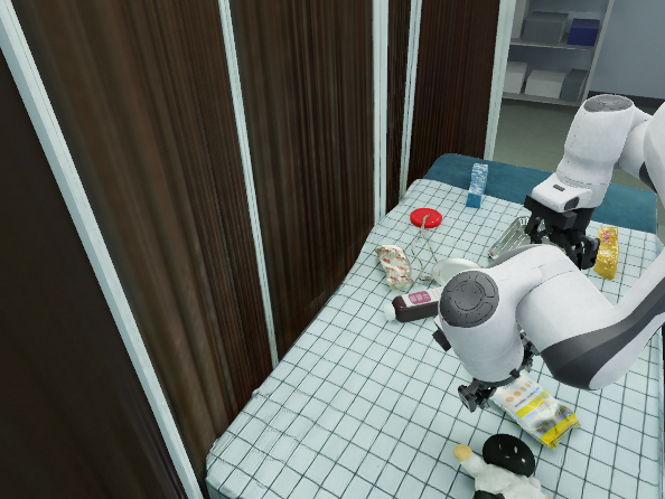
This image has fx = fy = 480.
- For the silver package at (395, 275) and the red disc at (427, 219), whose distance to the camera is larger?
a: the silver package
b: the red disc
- b
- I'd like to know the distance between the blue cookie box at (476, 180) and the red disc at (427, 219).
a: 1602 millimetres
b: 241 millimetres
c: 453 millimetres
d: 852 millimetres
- b
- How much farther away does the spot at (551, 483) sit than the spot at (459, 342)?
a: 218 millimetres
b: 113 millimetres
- a
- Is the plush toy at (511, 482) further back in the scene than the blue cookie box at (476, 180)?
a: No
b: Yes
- a
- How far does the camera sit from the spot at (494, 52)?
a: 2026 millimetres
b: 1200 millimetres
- a
